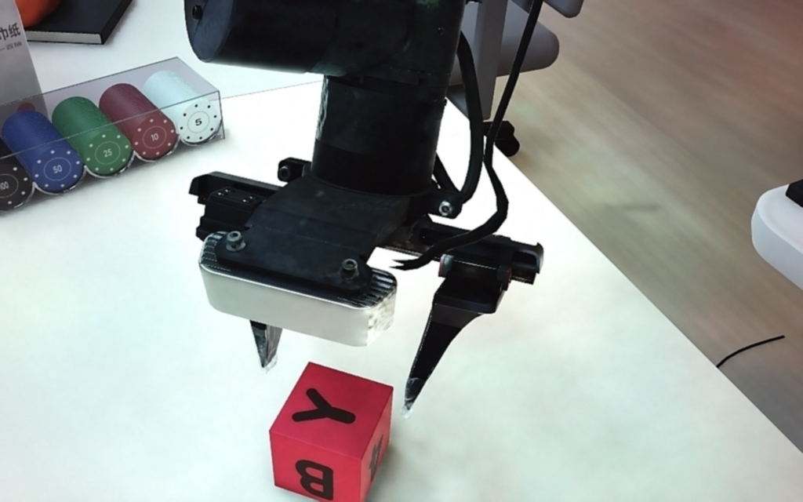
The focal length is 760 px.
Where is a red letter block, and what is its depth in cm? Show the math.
Pixel: (349, 438)
Edges: (310, 498), (347, 373)
Span in pixels = √((347 − 310)² + (498 − 373)²) = 130 px
Actual span ≈ 7.0 cm
Depth = focal length × actual span ÷ span in pixels = 760 × 7.0 ÷ 130 = 40.9 cm
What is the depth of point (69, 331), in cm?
49.5
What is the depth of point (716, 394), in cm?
48.5
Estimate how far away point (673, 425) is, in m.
0.464
